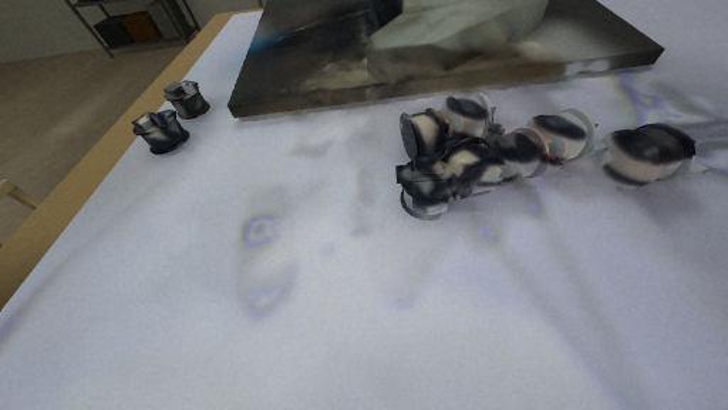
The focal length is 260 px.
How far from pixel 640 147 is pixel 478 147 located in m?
0.084

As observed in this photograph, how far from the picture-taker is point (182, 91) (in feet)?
0.816

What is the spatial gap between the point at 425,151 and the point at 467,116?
38mm

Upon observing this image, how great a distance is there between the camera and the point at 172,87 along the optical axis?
9.66 inches

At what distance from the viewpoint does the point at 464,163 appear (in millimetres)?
152

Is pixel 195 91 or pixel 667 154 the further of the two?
pixel 195 91

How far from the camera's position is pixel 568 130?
0.154 metres

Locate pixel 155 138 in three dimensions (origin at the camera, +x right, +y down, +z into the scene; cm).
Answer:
(-17.6, -5.6, 21.7)

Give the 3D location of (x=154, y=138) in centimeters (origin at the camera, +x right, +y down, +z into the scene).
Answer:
(-17.7, -5.6, 21.7)

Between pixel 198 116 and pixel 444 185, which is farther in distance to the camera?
pixel 198 116

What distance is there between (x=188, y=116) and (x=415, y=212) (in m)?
0.252

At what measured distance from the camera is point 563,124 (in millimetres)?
156

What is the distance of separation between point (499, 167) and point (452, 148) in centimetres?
2.9

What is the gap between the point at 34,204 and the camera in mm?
877

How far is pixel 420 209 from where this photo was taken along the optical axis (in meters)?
0.157

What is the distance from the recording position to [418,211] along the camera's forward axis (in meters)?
0.158

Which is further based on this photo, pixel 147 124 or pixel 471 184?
pixel 147 124
